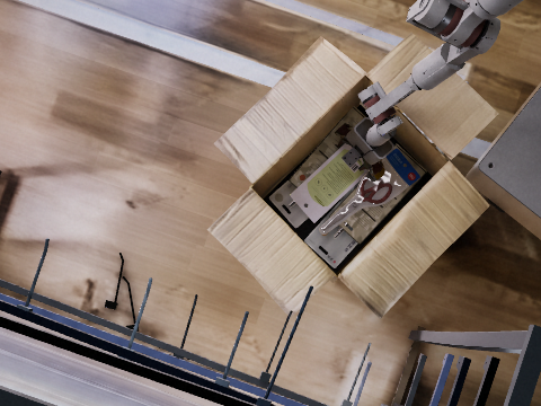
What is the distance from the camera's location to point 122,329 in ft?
7.566

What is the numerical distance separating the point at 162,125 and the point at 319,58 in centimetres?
53.1

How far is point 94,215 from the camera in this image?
278.3cm

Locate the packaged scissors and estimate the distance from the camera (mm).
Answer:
(369, 188), 2638 mm

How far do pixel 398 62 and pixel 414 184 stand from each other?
1.187ft

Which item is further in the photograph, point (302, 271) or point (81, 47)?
point (81, 47)

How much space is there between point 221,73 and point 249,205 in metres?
0.536

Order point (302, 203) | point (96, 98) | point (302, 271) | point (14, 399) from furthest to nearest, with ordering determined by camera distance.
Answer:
point (96, 98) → point (302, 203) → point (302, 271) → point (14, 399)

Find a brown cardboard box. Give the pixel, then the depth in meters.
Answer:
(399, 254), 2.383 meters

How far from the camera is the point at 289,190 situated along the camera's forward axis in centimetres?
267.8

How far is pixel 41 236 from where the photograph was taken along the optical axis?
2783mm

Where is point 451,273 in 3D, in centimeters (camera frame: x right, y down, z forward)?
(40.5, 15.8, 274.6)

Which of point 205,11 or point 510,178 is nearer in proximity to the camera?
point 510,178

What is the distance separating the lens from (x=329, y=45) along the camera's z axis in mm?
2408

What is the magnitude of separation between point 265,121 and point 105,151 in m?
0.547

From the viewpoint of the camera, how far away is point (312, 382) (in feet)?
8.967

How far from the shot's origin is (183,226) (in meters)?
2.775

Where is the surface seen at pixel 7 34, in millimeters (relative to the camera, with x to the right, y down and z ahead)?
(-606, -388, 2829)

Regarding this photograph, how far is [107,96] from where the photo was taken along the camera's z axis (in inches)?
110.54
